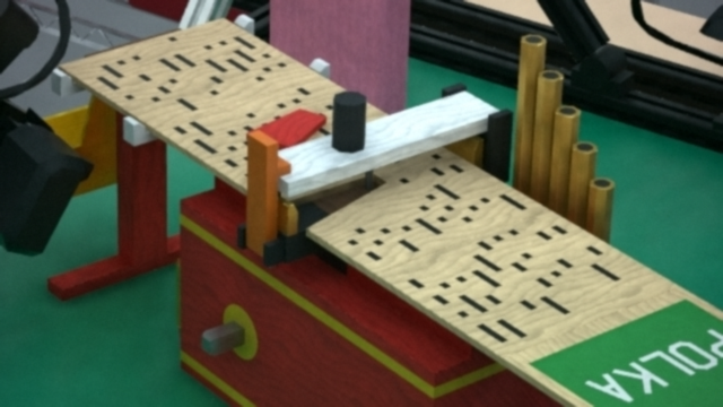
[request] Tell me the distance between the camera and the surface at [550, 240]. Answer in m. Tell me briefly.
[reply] The depth is 1.28 m.
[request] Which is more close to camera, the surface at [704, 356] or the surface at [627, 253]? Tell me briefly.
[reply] The surface at [704, 356] is closer.
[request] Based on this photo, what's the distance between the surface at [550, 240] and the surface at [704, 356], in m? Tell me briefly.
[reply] Estimated: 0.12 m.
